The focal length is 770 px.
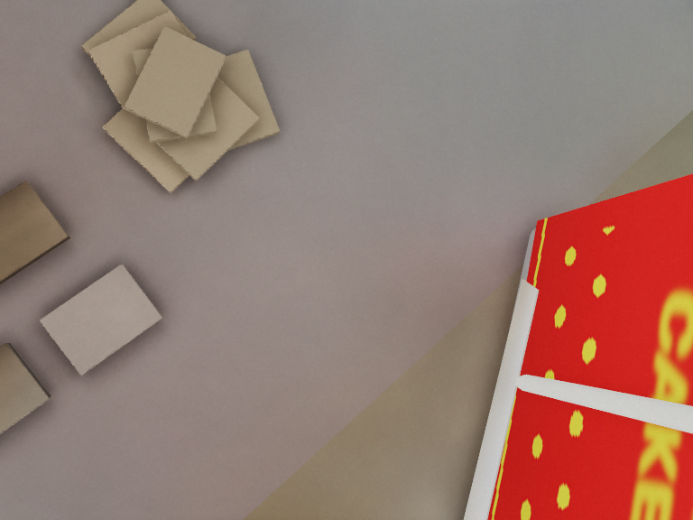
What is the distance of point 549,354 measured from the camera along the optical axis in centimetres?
41.2

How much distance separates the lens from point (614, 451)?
32.7 cm

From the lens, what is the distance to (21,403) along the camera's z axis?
1.354 ft

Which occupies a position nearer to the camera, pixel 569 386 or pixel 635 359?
pixel 635 359

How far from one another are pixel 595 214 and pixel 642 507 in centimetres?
16.1

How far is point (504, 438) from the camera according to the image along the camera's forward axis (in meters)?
0.437

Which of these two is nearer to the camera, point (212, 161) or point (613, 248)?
point (613, 248)

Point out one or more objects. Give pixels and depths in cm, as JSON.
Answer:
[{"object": "light grey tile", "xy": [119, 294], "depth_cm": 42.7}, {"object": "brown tile", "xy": [23, 218], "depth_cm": 42.0}]

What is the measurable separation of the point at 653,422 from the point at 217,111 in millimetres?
287

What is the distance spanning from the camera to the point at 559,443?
14.78 inches

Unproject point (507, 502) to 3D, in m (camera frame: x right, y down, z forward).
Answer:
(0.088, 0.132, 0.413)

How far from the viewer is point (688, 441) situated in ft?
0.923

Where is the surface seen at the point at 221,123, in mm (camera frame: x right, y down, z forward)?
(-72, -79, 445)

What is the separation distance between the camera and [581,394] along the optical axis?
35.9 centimetres

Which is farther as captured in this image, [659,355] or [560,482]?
[560,482]

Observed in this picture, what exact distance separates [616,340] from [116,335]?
0.262 m

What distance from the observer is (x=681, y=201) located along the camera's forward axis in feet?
1.074

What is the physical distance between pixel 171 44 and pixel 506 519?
0.319 meters
